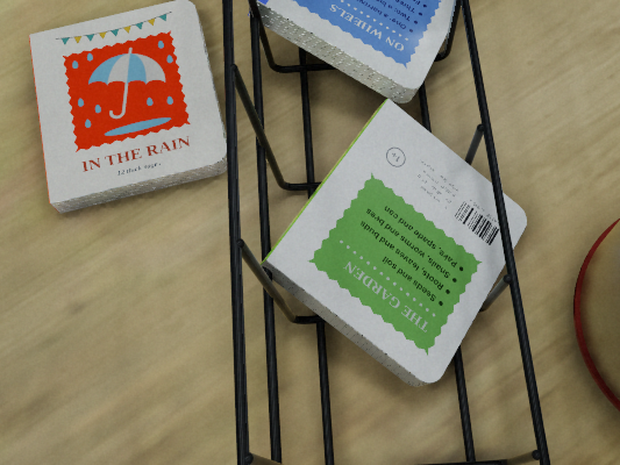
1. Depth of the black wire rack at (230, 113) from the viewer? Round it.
26 centimeters
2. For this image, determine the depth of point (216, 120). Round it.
37 centimeters
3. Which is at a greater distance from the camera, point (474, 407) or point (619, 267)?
Point (474, 407)
